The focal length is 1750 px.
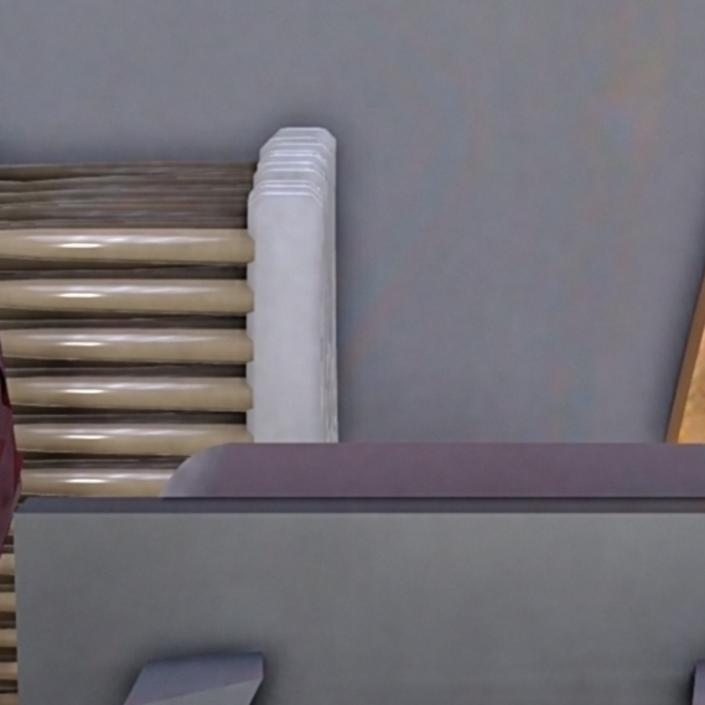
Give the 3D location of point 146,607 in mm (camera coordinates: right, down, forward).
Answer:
(-6, 7, 52)

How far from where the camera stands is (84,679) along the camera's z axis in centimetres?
5.2

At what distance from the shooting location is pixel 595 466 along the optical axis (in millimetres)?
63

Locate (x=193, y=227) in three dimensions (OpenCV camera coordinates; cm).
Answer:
(-1.7, -1.4, 19.4)

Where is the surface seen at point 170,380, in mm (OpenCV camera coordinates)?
(-20, 3, 192)

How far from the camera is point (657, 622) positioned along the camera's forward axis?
5.1 centimetres

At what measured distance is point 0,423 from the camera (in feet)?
0.498

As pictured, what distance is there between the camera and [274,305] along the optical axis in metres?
0.190

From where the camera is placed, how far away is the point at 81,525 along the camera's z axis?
0.051 m

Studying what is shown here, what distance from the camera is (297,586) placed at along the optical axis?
51 mm

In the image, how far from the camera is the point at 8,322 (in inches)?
7.82

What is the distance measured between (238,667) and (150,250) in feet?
0.467

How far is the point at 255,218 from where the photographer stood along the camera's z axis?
0.622 ft
